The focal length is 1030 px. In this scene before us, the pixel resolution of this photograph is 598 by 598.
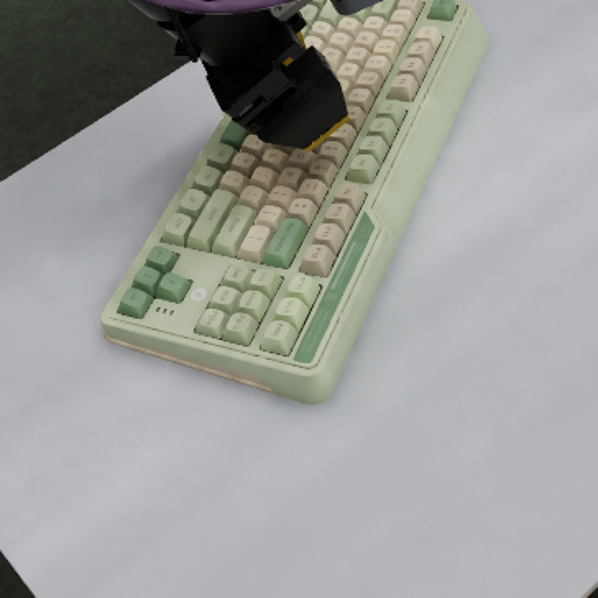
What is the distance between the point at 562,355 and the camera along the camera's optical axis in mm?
651

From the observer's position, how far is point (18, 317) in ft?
2.281

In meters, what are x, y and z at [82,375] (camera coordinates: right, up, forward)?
(-0.141, -0.050, 0.663)

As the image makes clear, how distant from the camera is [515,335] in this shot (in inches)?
26.06

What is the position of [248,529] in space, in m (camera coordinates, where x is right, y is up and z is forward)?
(-0.029, -0.133, 0.589)

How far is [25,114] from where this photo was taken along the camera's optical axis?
1.791 m

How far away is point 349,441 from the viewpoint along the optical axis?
0.622m

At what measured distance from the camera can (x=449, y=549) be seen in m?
0.576

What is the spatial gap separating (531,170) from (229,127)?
0.713 ft

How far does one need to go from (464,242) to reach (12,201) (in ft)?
1.094

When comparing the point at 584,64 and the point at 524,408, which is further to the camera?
the point at 584,64

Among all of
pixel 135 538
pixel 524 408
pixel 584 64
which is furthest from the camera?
pixel 584 64

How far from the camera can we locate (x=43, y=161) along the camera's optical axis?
0.789 metres

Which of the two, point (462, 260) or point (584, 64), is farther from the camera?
point (584, 64)

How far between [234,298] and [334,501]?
0.472ft

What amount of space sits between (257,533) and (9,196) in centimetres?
34.0

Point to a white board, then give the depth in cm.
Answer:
[398,511], 59.2 cm

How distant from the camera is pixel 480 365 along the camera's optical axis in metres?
0.650
